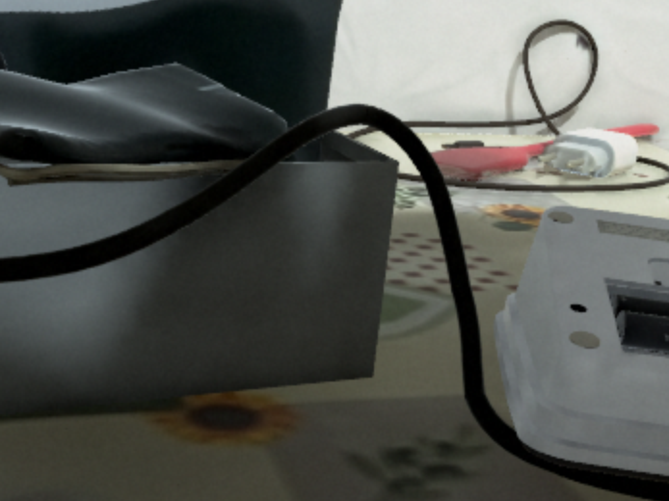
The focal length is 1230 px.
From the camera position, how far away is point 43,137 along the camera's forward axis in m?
0.30

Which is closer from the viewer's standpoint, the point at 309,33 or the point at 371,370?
the point at 371,370

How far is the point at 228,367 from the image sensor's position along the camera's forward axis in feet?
1.24

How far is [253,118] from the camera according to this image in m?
0.40

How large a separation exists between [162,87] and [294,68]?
0.05 meters

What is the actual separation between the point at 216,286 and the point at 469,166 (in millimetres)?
374

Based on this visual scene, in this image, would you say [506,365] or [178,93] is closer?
[506,365]

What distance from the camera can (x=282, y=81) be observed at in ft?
1.44

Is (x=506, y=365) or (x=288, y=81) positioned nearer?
(x=506, y=365)

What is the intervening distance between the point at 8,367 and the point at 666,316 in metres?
0.19

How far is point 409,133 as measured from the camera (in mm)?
381

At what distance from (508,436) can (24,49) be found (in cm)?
21.8

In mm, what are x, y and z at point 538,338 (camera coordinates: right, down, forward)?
(59, 25, 355)

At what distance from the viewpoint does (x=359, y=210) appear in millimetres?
380

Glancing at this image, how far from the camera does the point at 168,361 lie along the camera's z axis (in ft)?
1.21

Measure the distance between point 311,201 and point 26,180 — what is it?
3.97 inches

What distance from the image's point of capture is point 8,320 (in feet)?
1.14

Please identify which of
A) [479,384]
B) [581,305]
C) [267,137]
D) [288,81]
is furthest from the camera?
[288,81]

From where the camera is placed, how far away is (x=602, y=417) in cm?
31.2

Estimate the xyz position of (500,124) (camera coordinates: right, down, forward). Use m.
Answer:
(0.117, -0.089, 0.862)

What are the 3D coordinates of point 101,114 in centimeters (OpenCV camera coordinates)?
(-6.4, -3.8, 35.1)

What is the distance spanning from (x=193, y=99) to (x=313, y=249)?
69 mm

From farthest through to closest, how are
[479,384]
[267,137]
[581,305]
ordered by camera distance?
[267,137]
[479,384]
[581,305]
